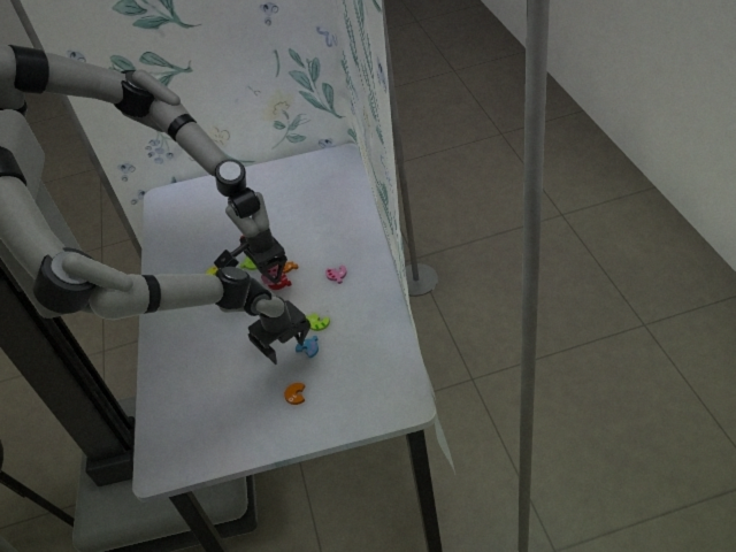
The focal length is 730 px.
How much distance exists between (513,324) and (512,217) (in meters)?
0.547

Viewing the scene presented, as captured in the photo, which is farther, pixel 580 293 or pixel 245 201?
pixel 580 293

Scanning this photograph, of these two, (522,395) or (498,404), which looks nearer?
(522,395)

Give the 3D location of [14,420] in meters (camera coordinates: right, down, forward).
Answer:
(-1.209, 0.493, 2.503)

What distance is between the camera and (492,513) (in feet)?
6.678

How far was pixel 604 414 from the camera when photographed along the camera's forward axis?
2.203 m

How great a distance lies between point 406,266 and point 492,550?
111.7cm

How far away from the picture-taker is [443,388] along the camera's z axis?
2.351m

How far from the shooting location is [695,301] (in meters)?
2.453

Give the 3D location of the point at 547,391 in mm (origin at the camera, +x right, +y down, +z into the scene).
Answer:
(562, 361, 2287)

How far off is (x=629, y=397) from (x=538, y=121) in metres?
1.644

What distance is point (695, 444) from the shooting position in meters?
2.095

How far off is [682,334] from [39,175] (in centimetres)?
194.5

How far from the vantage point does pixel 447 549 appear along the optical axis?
1.983m

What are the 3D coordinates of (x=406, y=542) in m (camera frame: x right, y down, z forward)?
(0.106, 0.732, 2.012)

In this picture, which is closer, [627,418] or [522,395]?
[522,395]

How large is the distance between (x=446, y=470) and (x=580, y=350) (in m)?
0.612

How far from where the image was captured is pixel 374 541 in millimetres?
2027

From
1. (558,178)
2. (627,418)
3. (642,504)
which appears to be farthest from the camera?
(558,178)

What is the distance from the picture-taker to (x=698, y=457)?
2.067 m

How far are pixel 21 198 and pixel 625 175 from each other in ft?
7.906

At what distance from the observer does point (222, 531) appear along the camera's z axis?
1.995 m

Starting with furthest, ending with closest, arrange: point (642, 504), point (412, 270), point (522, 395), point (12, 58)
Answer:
point (412, 270) > point (642, 504) > point (12, 58) > point (522, 395)
